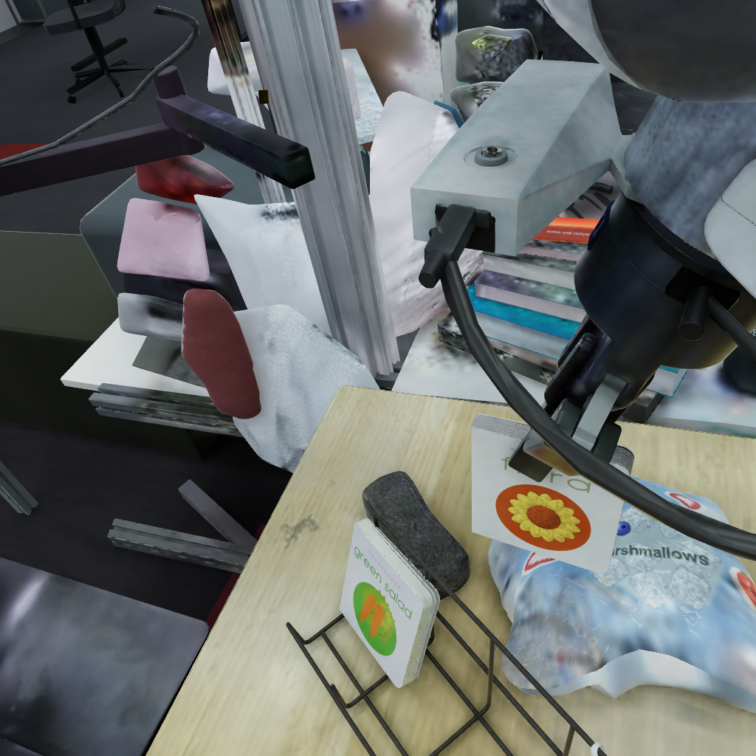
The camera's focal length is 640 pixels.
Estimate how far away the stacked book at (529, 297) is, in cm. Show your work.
Physical size ~ 3.6 cm
Opposite edges: (527, 309), (534, 281)
Apparent size = sqrt((534 - 527)**2 + (309 - 281)**2) = 29 px
Depth = focal length * physical size / apparent size = 640 * 3.6 / 29 = 79.4 cm
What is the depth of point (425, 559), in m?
0.553
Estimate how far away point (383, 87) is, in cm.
163.4
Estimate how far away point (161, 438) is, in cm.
174.2
